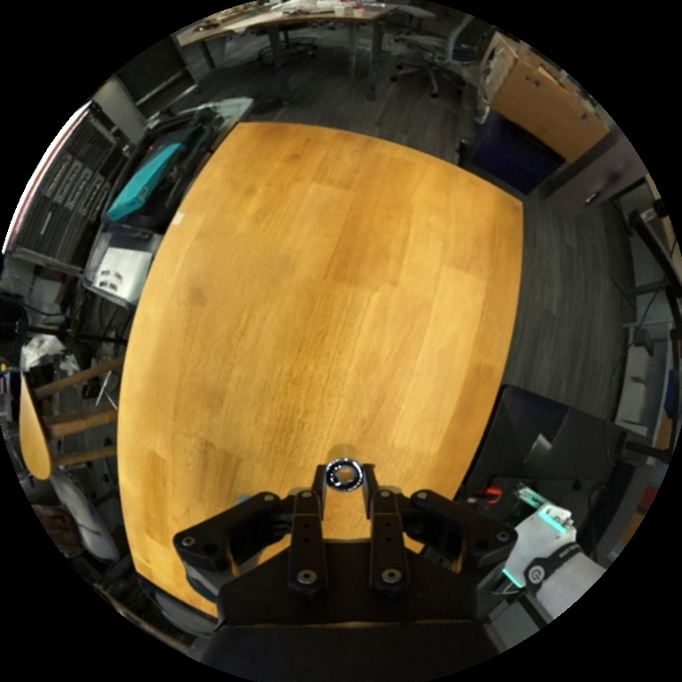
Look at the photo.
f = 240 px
Would you say the shiny metal cylinder at (349, 480) sits under 3 inches away from the camera?

No

camera to the stool at (114, 365) distance pls
Roughly is fine. Don't use digits.

Twenty-nine inches

Let me know whether pixel (326, 402) is farther from the camera than 7 inches.

Yes

